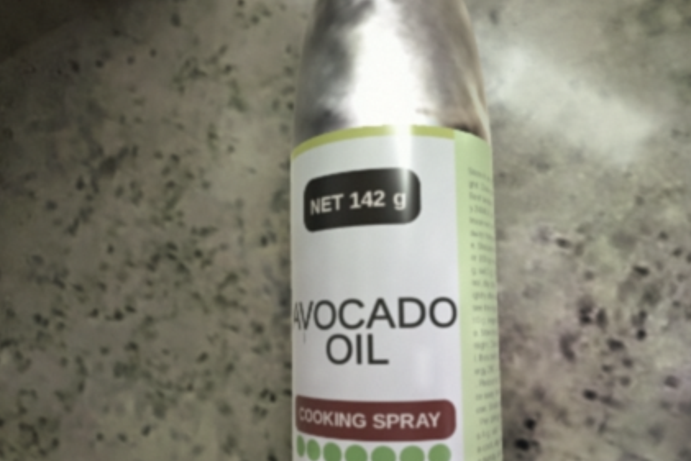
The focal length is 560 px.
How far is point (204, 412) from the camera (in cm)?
18.0
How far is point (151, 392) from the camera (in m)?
0.183
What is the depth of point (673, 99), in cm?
16.2
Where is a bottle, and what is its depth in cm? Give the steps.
Location: (365, 250)
Edges: (292, 285), (497, 282)
Span in pixels = √((497 - 292)² + (285 - 282)²) = 205 px
Physical span ≈ 4.8 cm
Distance = focal length × physical span / span in pixels = 560 × 4.8 / 205 = 13.1 cm
